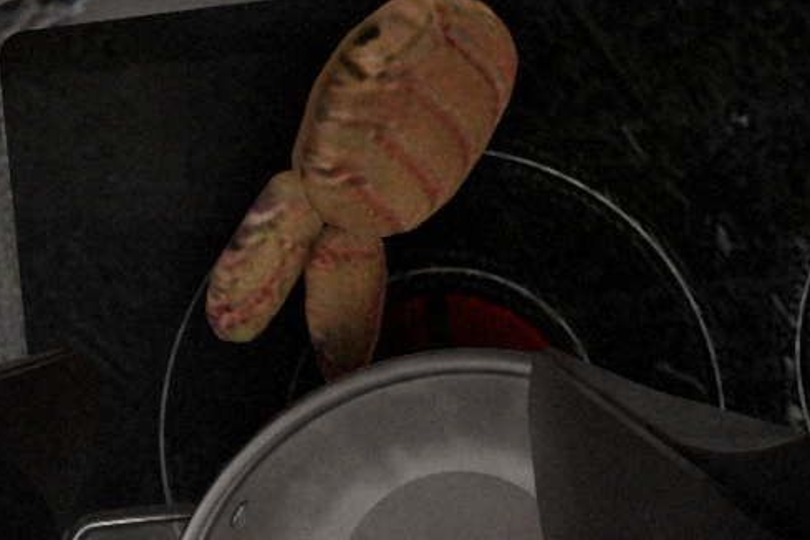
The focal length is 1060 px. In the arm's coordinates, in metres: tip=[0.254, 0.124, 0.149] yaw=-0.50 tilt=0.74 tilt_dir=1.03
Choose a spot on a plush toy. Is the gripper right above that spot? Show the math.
Plush toy: pixel (426, 116)
Going straight down, the gripper lands at: (331, 338)
Gap right in the picture ≈ 0.016 m
Gap up in the picture ≈ 0.039 m
Picture right, in the arm's axes = (cos(yaw), sin(yaw)) = (cos(-0.50), sin(-0.50)) = (0.878, -0.479)
Picture up, in the arm's axes = (-sin(yaw), cos(yaw)) = (0.479, 0.878)
Move = gap right * picture right + gap up * picture up = 0.016 * (0.878, -0.479) + 0.039 * (0.479, 0.878) = (0.033, 0.027) m
Target = tip + move = (0.254, 0.124) + (0.033, 0.027) = (0.287, 0.151) m
Distance to move = sqrt(0.033^2 + 0.027^2) = 0.043 m
Lined up (within 0.02 m)? 0.043 >= 0.02, so no
